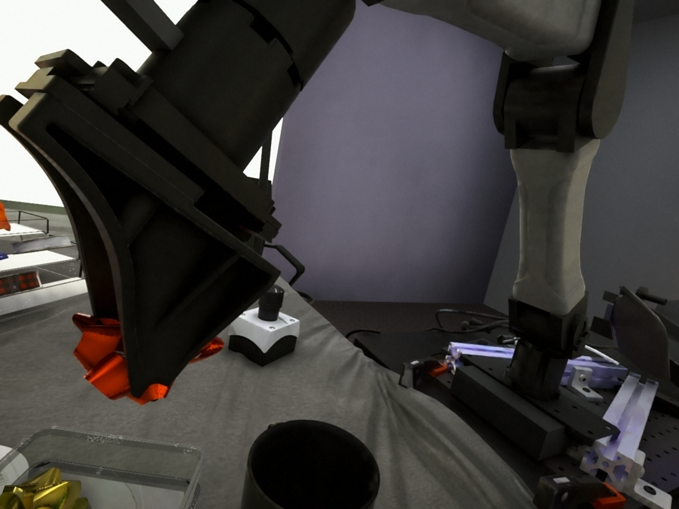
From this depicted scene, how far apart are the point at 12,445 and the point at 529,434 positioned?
518mm

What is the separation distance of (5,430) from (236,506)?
22.6cm

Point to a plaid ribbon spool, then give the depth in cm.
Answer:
[13,283], 49.9 cm

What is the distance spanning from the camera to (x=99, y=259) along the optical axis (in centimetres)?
17.8

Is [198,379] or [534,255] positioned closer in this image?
[534,255]

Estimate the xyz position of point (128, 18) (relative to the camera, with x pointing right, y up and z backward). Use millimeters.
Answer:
(-79, 88, -141)

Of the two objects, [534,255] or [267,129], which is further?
[534,255]

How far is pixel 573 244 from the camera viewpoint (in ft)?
1.348

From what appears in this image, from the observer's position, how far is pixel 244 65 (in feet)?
0.487

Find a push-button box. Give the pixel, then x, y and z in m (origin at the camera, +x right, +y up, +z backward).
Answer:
[268,331], at (-0.100, -0.107, -0.528)

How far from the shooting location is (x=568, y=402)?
49.1 centimetres

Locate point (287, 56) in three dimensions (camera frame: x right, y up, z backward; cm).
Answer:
(-2.2, 8.4, -15.9)

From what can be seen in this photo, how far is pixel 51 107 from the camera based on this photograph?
9.6 centimetres

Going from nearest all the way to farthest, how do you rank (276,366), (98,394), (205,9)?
(205,9) → (98,394) → (276,366)

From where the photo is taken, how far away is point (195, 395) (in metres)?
0.443

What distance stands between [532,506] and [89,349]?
1.330 ft

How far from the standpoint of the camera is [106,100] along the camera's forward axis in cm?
10.7

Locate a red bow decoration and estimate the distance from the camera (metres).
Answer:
(94, 358), 0.160 metres

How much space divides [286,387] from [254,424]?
90mm

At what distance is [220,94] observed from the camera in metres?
0.145
